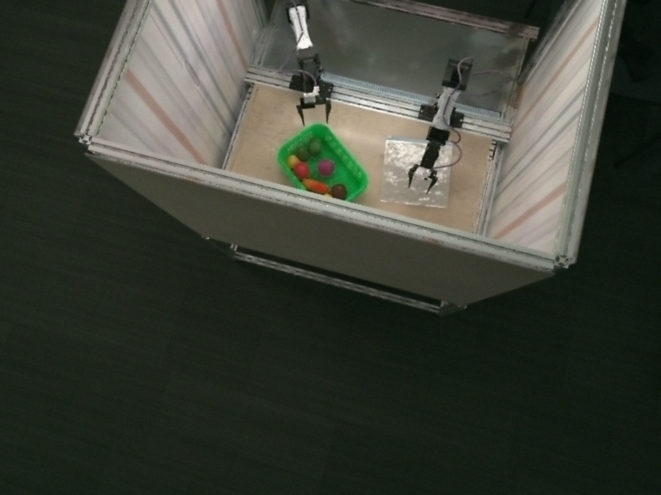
Which object, the point at (351, 491) or the point at (293, 241), has more distance to the camera? Use a full sentence.
Of the point at (351, 491) and the point at (293, 241), the camera is farther from the point at (351, 491).
Which object, the point at (328, 458) or the point at (618, 51), has more distance to the camera? Use a full sentence.
Of the point at (328, 458) and the point at (618, 51), the camera is farther from the point at (328, 458).
what is distance between the point at (388, 362) and the point at (293, 241)
I need it in m. Use a full sentence.
The real-world distance between the point at (388, 362) and the point at (293, 241) is approximately 1.40 meters.
